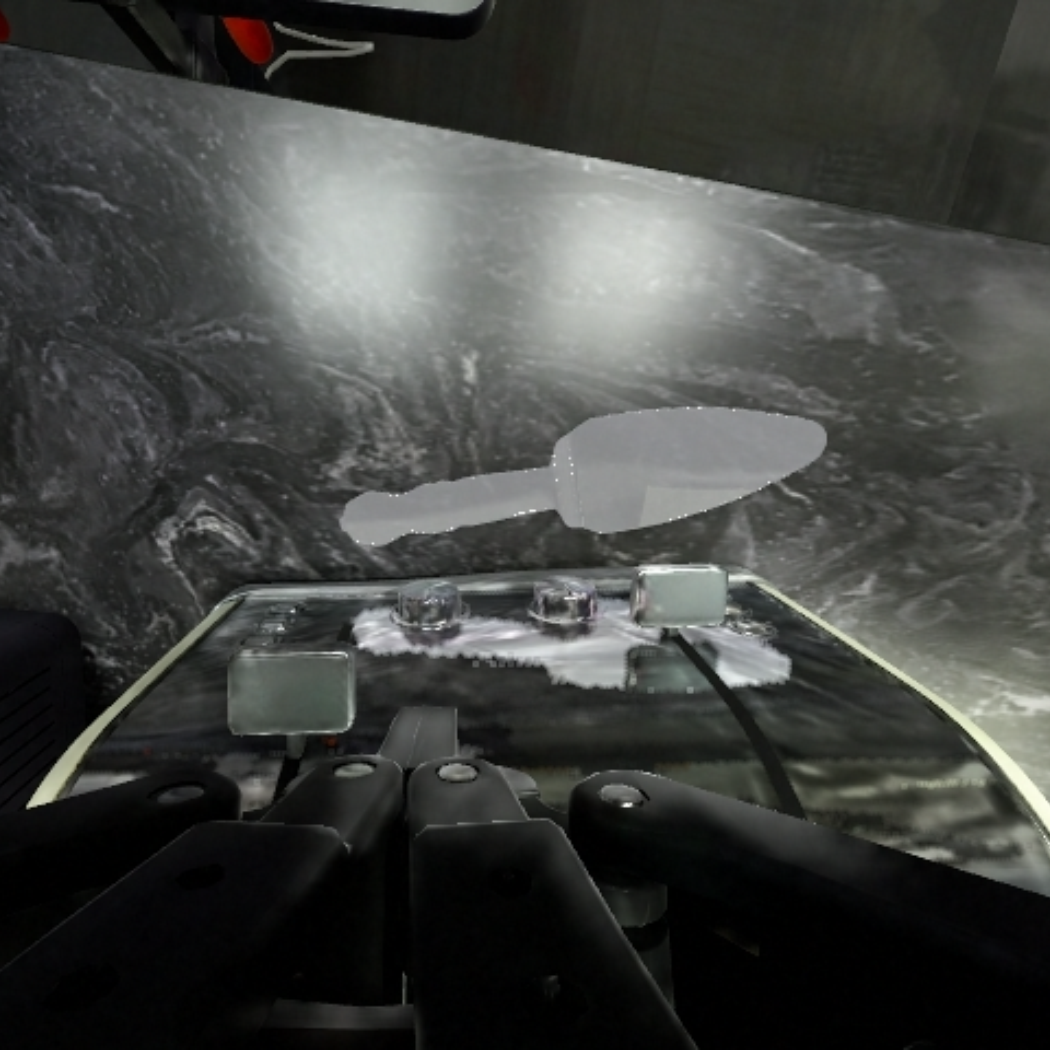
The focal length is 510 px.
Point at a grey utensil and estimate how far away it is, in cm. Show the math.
Pixel: (666, 486)
Opposite edges: (339, 519), (826, 437)
Span in pixels = sqrt((826 - 339)^2 + (519 - 437)^2) = 494 px
Real span ≈ 23.9 cm
Distance from the camera = focal length * real span / span in pixels = 510 * 23.9 / 494 = 24.7 cm
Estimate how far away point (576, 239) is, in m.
0.237
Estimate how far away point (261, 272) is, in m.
0.239
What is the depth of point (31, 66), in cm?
22.2
